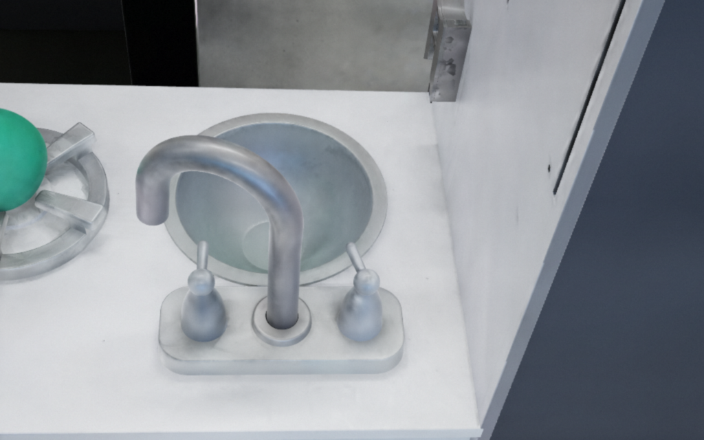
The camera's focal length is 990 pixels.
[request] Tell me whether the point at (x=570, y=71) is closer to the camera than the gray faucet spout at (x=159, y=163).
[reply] yes
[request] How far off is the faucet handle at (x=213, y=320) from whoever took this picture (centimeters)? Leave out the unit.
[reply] 61.5
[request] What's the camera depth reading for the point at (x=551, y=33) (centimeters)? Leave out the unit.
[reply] 47.5
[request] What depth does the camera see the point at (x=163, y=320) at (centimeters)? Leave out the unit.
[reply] 63.5
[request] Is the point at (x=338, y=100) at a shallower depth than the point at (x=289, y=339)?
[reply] no
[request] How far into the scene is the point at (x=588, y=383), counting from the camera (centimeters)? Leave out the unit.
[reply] 60.9
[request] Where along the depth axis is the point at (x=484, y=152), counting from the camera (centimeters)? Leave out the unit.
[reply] 61.4
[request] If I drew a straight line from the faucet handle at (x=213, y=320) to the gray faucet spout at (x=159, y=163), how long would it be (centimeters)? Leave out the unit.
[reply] 12.0
